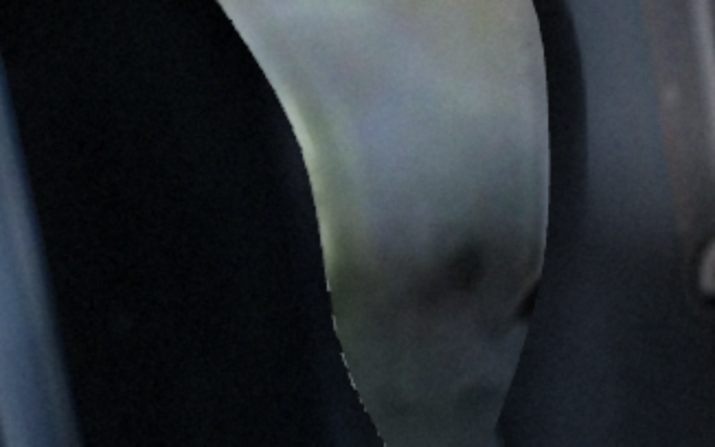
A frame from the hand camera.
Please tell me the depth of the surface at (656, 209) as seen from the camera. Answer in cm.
20.9 centimetres
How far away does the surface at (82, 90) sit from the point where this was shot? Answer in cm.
18.8 centimetres
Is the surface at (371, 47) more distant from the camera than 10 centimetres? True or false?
True
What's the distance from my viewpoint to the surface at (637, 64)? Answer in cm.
20.5 centimetres
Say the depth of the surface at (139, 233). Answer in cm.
19.3 centimetres
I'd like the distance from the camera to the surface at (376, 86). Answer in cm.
18.2 centimetres
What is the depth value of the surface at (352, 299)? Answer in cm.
18.6 centimetres
